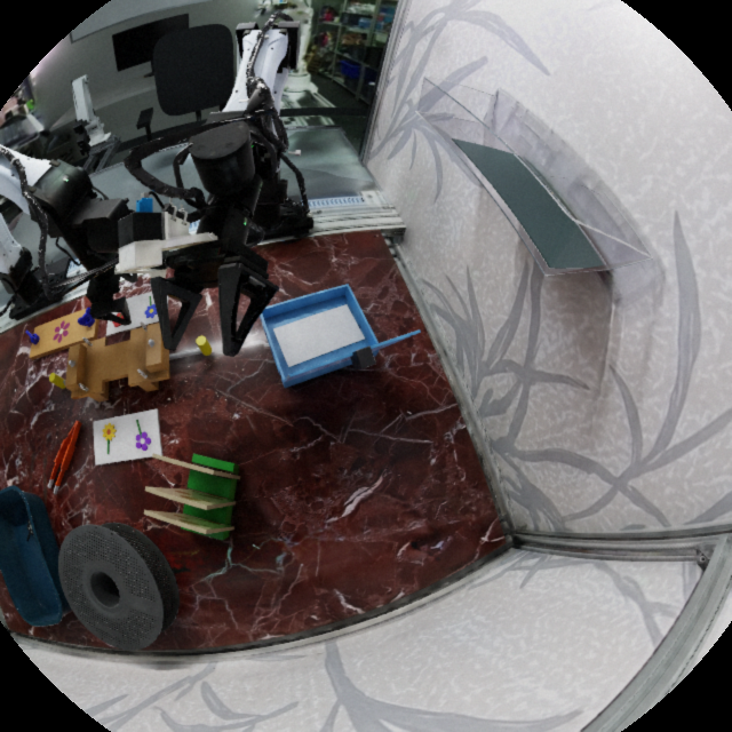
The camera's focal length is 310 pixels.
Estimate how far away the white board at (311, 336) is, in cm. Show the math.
Real size ~ 13.9 cm
Endpoints: (280, 348), (355, 320)
Size in pixels = sqrt((355 - 280)**2 + (348 - 320)**2) = 80 px
Depth = focal length * real size / size in pixels = 310 * 13.9 / 80 = 53.9 cm
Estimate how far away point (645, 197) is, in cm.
18.7
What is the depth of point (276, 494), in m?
0.41
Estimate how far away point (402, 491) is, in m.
0.45
